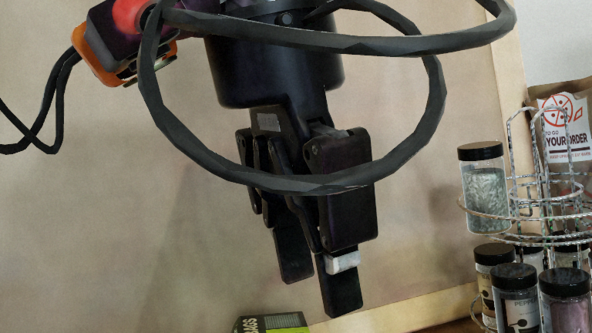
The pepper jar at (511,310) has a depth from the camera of 56 centimetres.
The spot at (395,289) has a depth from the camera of 69 centimetres.
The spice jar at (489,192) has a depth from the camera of 56 centimetres.
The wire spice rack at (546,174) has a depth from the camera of 61 centimetres.
